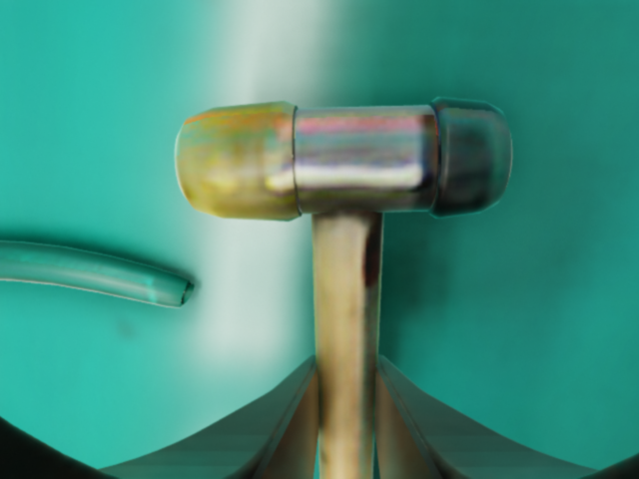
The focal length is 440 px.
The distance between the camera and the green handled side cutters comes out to 0.124 meters.
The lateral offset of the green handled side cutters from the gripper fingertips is 0.083 meters left.
